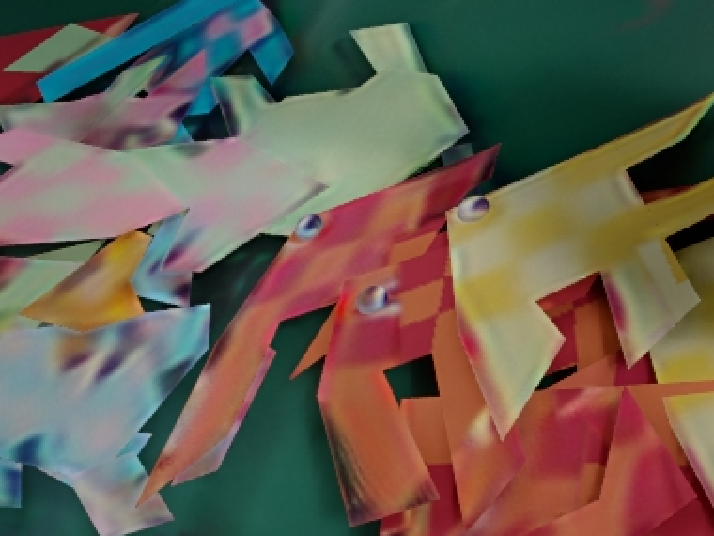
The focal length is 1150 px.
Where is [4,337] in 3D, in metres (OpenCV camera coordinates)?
(-0.152, 0.030, 0.502)

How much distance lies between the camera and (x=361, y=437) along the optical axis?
0.351 m

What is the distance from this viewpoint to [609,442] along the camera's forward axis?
1.051 ft

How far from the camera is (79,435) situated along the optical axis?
451 mm

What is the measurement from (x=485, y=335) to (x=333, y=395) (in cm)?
5.3

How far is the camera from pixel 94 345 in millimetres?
473

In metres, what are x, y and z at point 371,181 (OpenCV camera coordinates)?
(0.006, -0.034, 0.445)

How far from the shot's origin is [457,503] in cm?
32.9

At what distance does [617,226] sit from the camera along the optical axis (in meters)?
0.363

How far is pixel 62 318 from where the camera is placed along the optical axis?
0.489 metres

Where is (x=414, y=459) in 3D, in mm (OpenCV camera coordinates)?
(17, 55, 336)

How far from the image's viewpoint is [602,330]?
1.149 feet

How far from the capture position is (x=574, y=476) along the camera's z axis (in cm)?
31.9

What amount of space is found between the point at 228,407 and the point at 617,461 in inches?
5.91

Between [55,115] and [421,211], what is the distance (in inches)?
9.44
